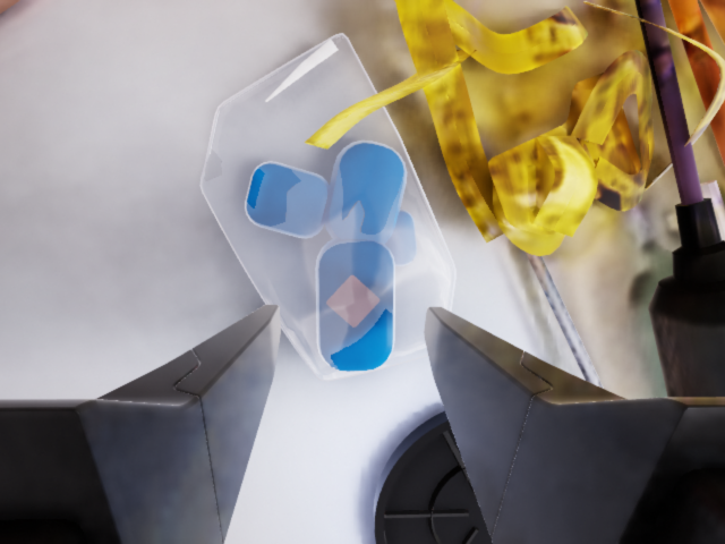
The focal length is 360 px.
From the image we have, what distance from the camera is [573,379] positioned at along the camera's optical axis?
0.067m

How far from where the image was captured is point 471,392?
0.264ft

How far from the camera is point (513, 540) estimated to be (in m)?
0.067

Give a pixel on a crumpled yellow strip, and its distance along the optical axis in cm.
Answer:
(538, 220), 10.5 cm

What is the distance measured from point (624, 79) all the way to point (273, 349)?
13.1cm

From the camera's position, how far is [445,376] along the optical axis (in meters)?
0.094

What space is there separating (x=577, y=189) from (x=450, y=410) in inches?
2.77

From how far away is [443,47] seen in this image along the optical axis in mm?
102

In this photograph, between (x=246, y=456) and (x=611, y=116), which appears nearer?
(x=246, y=456)

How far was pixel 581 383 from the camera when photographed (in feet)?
0.213

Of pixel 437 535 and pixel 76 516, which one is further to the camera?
pixel 437 535

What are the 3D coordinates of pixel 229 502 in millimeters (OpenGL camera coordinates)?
(-27, -47, -72)

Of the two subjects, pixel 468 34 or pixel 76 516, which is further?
pixel 468 34

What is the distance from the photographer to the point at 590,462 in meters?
0.049

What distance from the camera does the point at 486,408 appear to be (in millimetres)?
75

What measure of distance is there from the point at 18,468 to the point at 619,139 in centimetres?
16.8

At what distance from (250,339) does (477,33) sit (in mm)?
108

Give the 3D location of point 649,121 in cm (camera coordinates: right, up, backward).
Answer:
(9.8, 5.1, -12.4)

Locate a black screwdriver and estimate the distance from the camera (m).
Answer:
[697,305], 0.116 m
